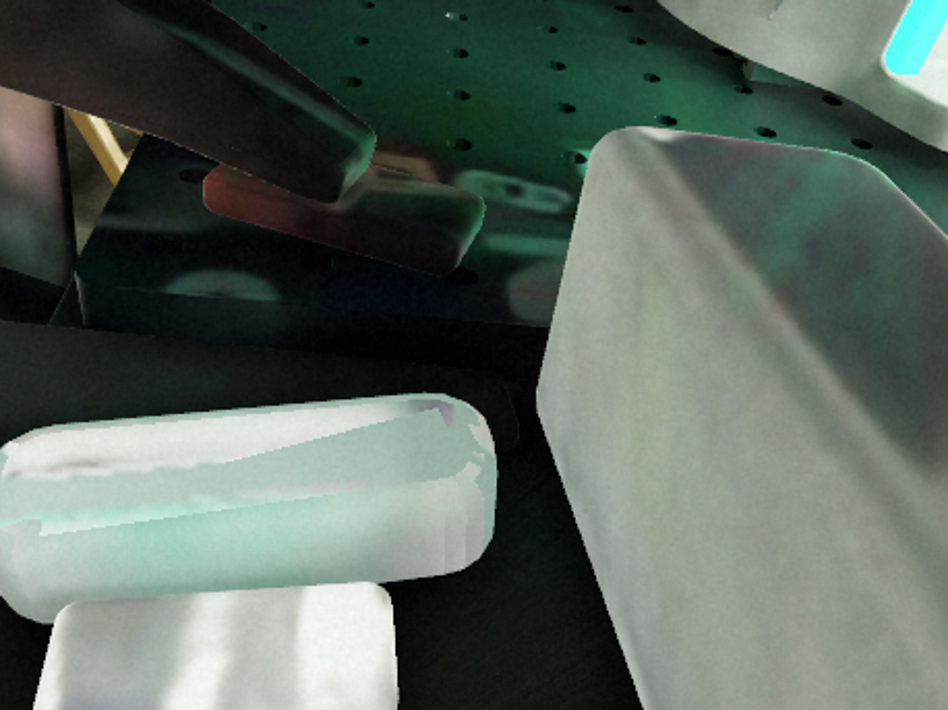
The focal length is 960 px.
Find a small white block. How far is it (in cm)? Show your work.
Pixel: (141, 694)
Opposite edges: (35, 705), (397, 681)
Span in pixels = √((397 − 35)² + (705 − 681)²) = 363 px
True span ≈ 3.7 cm
Distance from the camera = focal length × true span / span in pixels = 960 × 3.7 / 363 = 9.8 cm
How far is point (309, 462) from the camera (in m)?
0.125
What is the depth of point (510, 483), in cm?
15.2
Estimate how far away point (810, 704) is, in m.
0.085
